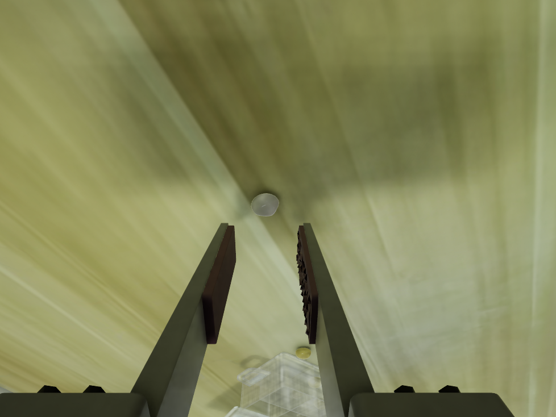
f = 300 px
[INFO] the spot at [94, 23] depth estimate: 11.9 centimeters
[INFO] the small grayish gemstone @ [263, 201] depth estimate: 15.8 centimeters
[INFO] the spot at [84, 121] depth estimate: 14.1 centimeters
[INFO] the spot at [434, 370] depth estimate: 27.5 centimeters
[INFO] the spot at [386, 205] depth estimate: 16.9 centimeters
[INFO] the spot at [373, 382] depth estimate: 28.7 centimeters
